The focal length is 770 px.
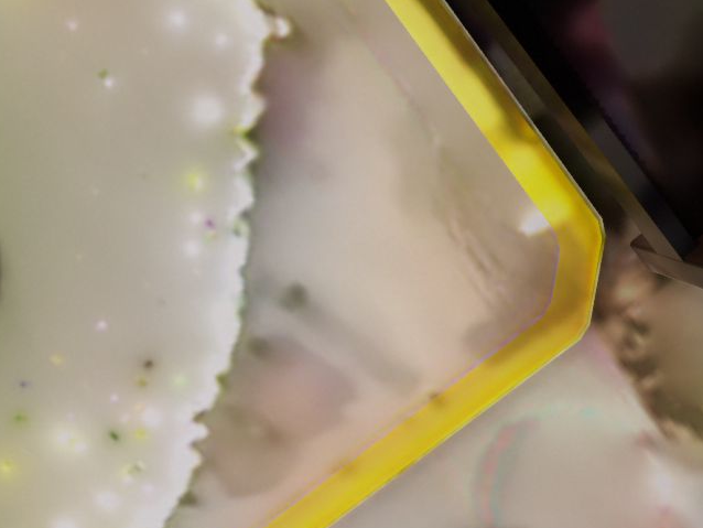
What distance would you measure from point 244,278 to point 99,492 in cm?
8.2

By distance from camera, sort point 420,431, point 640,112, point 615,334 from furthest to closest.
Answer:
1. point 615,334
2. point 420,431
3. point 640,112

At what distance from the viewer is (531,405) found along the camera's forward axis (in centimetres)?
26.3

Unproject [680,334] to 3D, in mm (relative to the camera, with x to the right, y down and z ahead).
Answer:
(112, 24, 262)

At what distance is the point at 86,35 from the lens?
21.8cm

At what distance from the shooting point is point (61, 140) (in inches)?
8.74

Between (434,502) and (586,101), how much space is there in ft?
0.471

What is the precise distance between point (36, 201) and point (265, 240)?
2.68 inches

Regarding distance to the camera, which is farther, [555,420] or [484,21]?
[555,420]

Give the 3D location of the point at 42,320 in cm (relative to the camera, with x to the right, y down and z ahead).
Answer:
(-9.3, 1.7, 23.0)

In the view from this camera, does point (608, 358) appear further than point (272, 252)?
Yes

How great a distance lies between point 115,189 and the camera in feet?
0.738

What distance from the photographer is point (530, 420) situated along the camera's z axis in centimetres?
26.4

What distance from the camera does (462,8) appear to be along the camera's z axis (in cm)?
24.2

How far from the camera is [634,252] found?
0.257m

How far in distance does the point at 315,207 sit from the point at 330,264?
0.058ft

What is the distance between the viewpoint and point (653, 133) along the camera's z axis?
0.716 ft

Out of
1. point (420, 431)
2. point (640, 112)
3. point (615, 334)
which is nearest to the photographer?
point (640, 112)

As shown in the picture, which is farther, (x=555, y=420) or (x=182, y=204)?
(x=555, y=420)

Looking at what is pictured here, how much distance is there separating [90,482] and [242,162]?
0.111m

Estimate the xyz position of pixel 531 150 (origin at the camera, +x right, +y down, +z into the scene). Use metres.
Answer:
(0.054, -0.034, 0.228)

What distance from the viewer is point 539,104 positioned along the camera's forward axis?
24.8 centimetres

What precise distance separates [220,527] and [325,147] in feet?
0.407
